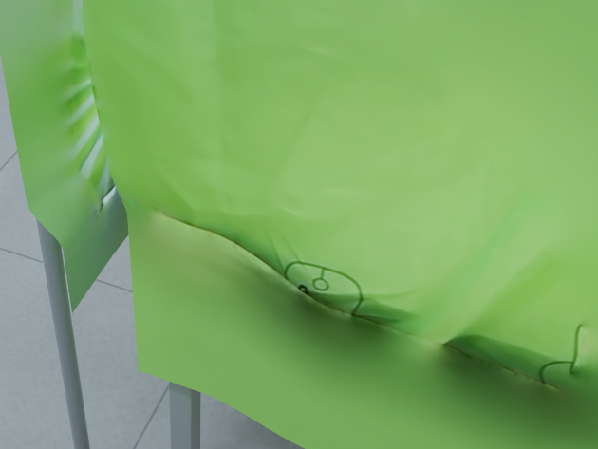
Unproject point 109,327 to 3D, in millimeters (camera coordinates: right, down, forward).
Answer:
(-369, 199, 1790)

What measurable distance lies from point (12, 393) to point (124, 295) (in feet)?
0.97

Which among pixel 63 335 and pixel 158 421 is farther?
pixel 158 421

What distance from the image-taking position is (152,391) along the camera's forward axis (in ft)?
5.55

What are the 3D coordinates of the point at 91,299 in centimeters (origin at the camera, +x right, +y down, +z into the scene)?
(-41.4, 15.0, 183.5)

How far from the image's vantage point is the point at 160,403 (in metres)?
1.68

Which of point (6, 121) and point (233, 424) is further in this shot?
point (6, 121)

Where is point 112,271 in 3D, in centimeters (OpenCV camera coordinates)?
(-38.4, 9.8, 189.0)

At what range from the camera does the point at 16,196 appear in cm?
202.5

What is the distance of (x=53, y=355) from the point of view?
1.73 metres

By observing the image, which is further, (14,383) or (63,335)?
(14,383)

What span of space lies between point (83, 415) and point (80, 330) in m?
0.58

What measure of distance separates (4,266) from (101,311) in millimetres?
238

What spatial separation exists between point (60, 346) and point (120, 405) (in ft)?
1.94

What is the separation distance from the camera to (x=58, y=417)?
1.64 meters

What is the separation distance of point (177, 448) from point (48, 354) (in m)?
0.46

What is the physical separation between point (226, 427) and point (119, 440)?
7.45 inches

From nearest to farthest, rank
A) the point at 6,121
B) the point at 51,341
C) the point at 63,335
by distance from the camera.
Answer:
the point at 63,335, the point at 51,341, the point at 6,121

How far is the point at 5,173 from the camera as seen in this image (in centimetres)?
207.4

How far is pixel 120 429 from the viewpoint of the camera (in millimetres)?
1631

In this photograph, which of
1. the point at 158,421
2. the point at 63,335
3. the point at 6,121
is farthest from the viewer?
the point at 6,121

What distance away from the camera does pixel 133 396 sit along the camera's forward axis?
168.2 cm

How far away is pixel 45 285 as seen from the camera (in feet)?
6.07
